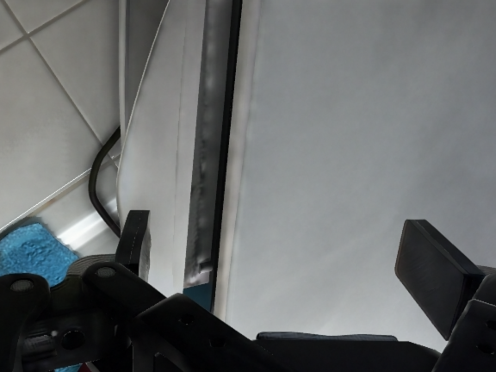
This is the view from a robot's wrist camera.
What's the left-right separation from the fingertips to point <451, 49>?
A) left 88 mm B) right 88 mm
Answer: B
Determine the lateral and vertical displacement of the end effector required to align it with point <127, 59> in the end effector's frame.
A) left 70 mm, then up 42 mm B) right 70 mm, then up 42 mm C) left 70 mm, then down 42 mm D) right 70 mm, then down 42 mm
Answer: A
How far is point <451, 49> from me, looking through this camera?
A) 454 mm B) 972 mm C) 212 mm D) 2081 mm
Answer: C
